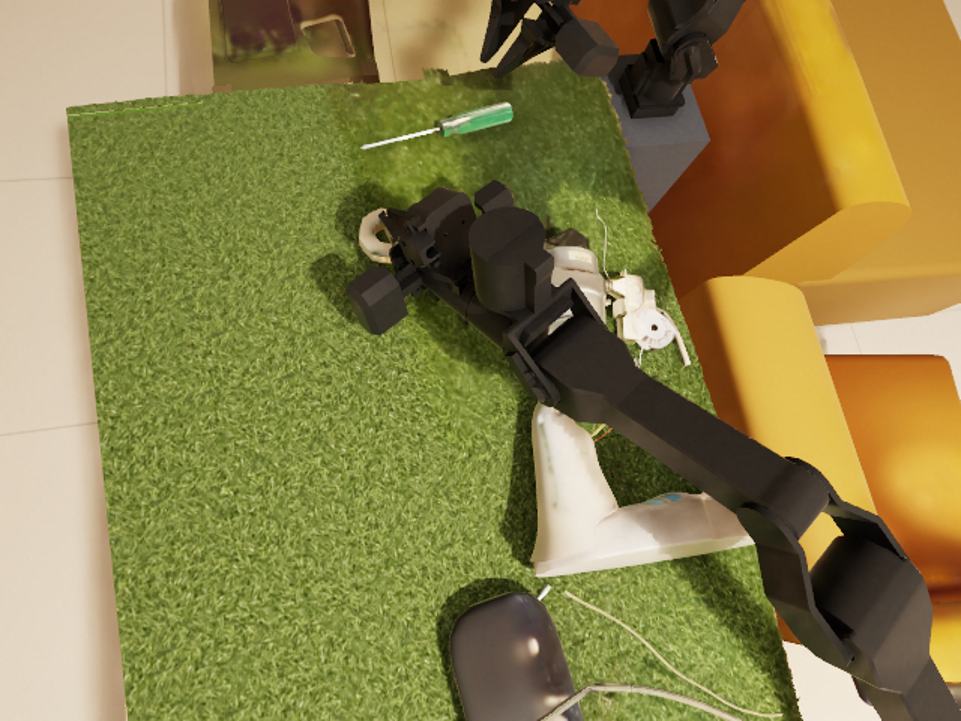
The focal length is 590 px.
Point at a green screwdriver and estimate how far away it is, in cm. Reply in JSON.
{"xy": [460, 123], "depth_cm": 67.6}
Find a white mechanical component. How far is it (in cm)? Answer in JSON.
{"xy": [638, 301], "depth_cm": 63.5}
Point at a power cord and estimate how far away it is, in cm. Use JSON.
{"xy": [631, 688], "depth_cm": 49.3}
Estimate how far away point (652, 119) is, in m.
0.755
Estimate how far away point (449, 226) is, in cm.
48.6
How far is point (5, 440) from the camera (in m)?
1.160
